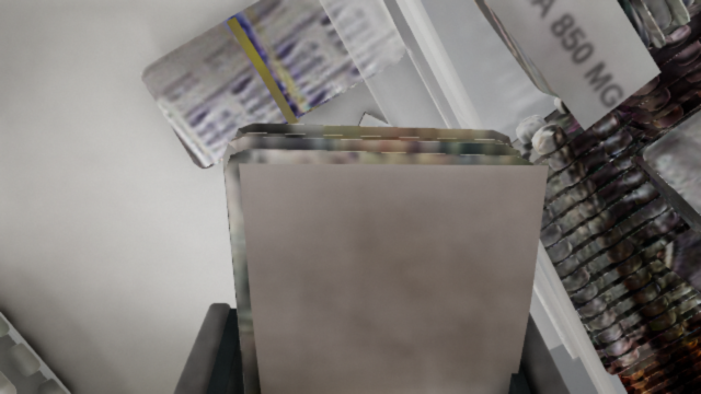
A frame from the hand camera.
| the spot at (215, 363) z distance from camera (inches) | 3 |
| viewer distance to the spot at (512, 204) (inches) | 3 |
| Euclidean the spot at (128, 233)–the spot at (215, 363) (inches) | 7 |
| viewer distance to the spot at (207, 57) (inches) | 7 |
| the spot at (169, 334) range from camera (inches) | 11 |
| camera depth of the spot at (128, 233) (inches) | 10 |
| the spot at (309, 275) depth from viewpoint (inches) | 3 |
